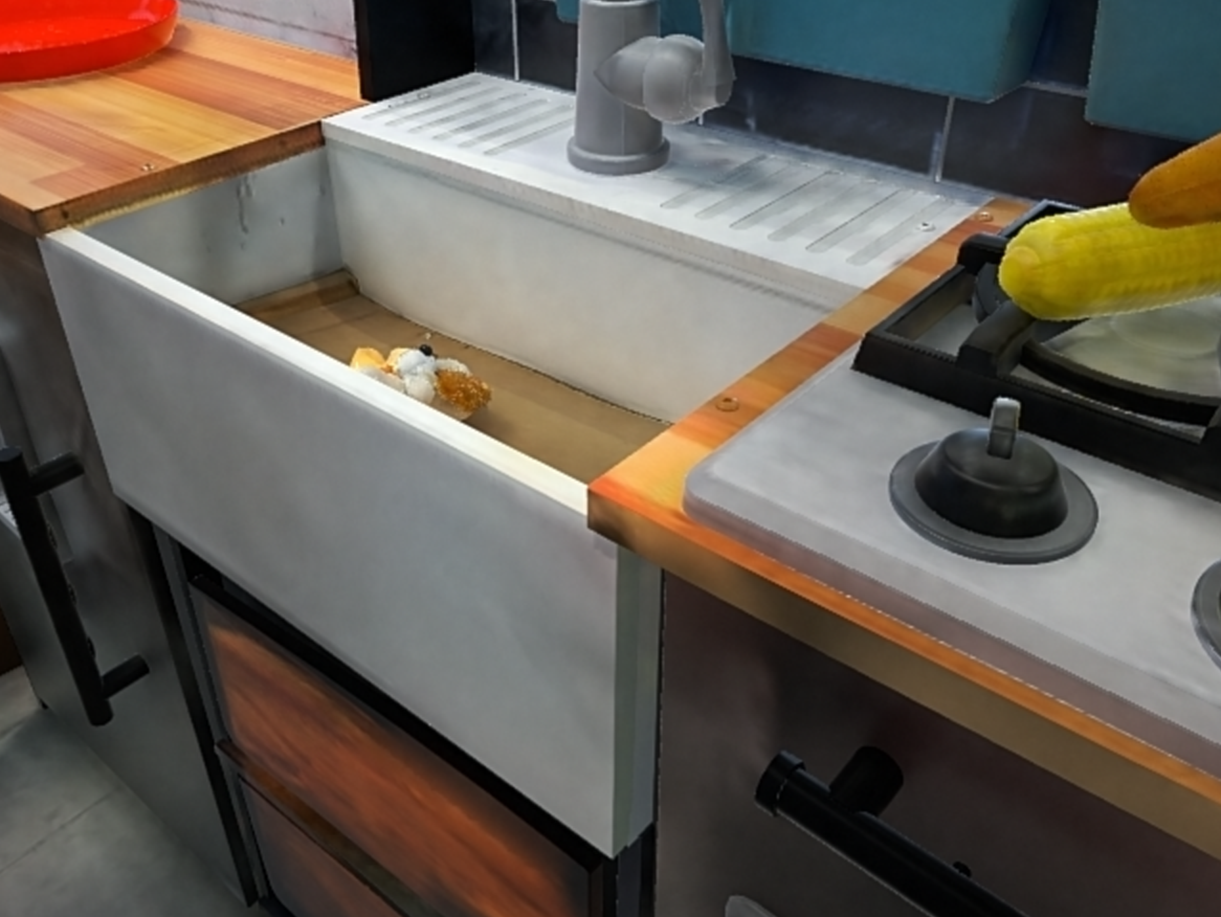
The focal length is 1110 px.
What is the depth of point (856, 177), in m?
0.509
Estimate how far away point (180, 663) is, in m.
0.670
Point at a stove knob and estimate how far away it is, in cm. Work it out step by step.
Pixel: (963, 485)
Opposite edges: (956, 432), (1032, 537)
Size in pixels = √((1032 - 956)² + (537 - 432)²) = 130 px
True size ≈ 3.2 cm
Distance = focal length · true size / size in pixels = 1110 · 3.2 / 130 = 27.3 cm
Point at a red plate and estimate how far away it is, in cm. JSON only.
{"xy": [138, 16], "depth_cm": 77.6}
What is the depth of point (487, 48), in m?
0.650
